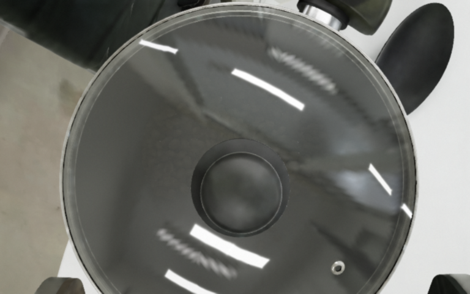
How far is the glass pot lid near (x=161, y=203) in front of your fingers, counting only the direction they point? Round it. Write numbers in words. Answer: Nine centimetres.
Check the distance from my fingertips to pixel (x=461, y=258). Round it. Write numbers in words. Answer: Thirty-four centimetres.
Given the gripper's current pointing direction, how far ahead of the fingertips is pixel (x=420, y=253)? Round it. Write numbers in words. Answer: Eighteen centimetres.
vertical offset of pixel (x=13, y=9) from the tool axis in the gripper frame? Round it. Write numbers in words. Answer: Seven centimetres up.
